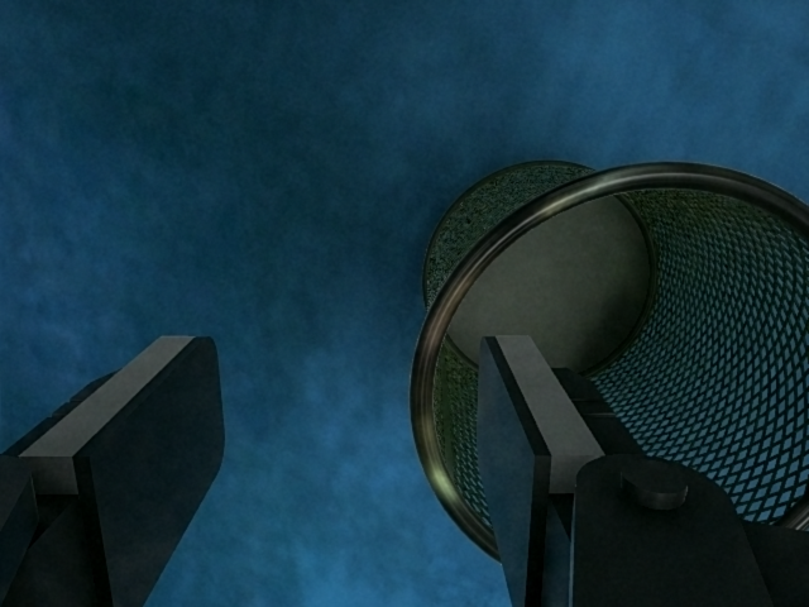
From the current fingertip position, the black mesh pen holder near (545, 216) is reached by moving 0.03 meters right, 0.03 meters up and 0.02 meters forward.
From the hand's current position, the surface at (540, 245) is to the right.
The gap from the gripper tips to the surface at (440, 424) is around 0.05 meters.
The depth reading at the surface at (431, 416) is 0.12 meters.
